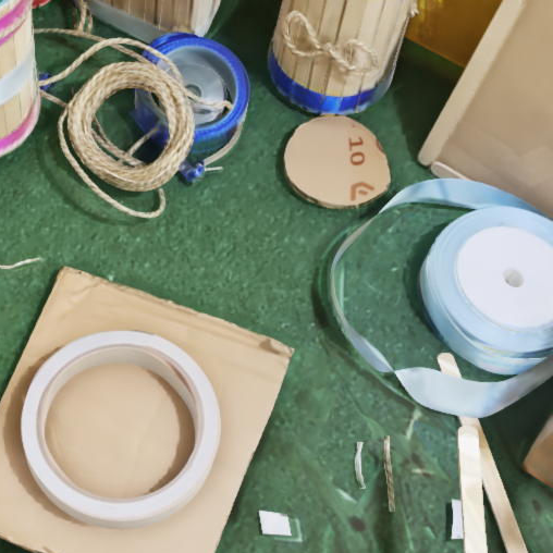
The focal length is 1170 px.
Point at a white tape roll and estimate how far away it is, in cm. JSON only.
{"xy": [40, 390], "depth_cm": 58.1}
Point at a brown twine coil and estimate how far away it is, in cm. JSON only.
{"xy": [168, 87], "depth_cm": 63.8}
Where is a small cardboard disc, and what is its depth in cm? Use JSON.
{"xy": [340, 158], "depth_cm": 66.1}
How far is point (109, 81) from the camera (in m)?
0.65
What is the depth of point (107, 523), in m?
0.56
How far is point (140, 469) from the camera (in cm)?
58.2
